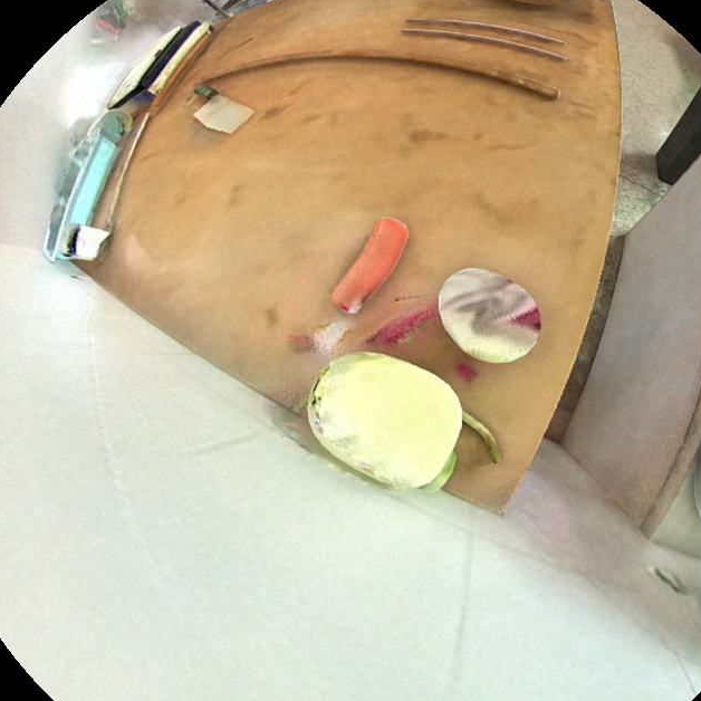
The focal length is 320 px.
The green cabbage at 399,435 has a depth from the camera of 213 mm.
From the viewpoint of this photo, the point at 442,294 is 235 mm away.
The z-distance from the camera to the turquoise plastic tub at 92,167 is 582 mm.
By my estimate, the orange carrot at 366,268 is 280 mm from the camera.
A straight line from the turquoise plastic tub at 92,167 to the white mottled block at 83,241 would be 313 mm long.
Between the point at 502,307 and the white mottled block at 83,241, the object deeper in the scene is the white mottled block at 83,241.
